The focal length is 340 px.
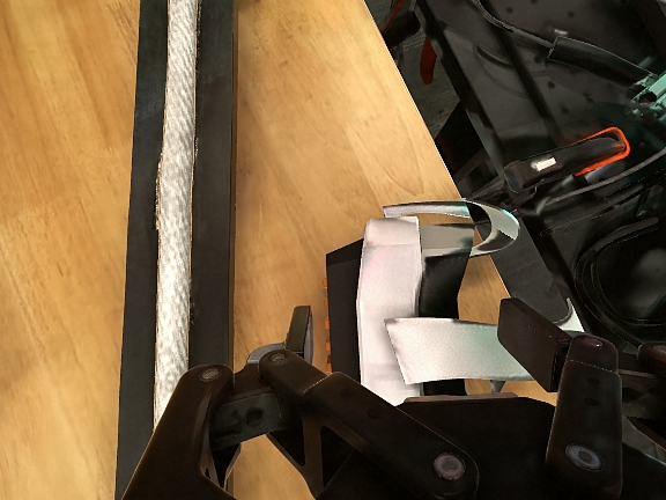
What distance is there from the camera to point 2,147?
1.001 ft

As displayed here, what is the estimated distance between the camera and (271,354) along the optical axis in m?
0.10

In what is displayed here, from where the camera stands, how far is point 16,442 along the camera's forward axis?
0.28 metres

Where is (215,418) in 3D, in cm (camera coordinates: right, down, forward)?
(-3.2, 4.6, 9.4)

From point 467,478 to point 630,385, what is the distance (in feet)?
0.26

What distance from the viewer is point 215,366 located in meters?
0.10

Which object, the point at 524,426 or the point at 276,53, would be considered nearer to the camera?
the point at 524,426

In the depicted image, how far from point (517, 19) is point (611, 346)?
31.8cm

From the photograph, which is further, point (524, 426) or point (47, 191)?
point (47, 191)

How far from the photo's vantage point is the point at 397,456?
6.2 cm

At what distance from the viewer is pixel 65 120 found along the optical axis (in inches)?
12.11

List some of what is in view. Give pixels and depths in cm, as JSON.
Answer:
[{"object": "white rope", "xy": [171, 361], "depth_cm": 21.2}, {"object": "white strapped gear", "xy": [400, 358], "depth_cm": 18.4}, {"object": "straight black board", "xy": [207, 317], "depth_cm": 22.8}]

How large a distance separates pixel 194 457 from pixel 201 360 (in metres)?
0.17

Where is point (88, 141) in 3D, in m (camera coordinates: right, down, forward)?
(-0.211, -0.094, 0.305)

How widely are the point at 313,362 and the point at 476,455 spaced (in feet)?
0.73

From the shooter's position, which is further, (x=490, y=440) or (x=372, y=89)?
(x=372, y=89)

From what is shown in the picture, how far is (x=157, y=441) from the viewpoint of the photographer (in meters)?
0.07

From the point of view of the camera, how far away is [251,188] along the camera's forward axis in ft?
0.98
